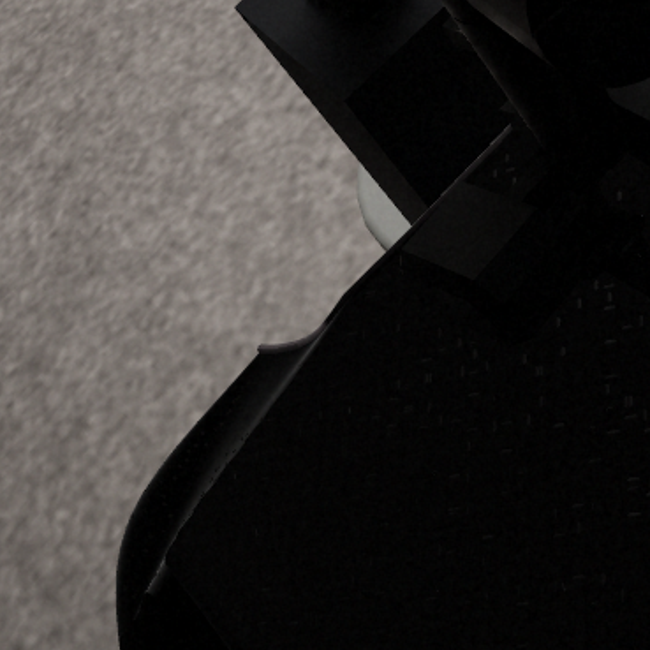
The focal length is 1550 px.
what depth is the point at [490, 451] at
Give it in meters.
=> 0.72 m
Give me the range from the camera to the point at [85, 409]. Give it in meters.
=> 2.04 m
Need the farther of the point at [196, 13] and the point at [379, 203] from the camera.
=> the point at [196, 13]
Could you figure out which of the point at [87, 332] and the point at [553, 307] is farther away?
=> the point at [87, 332]
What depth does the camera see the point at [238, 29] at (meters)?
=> 2.30 m
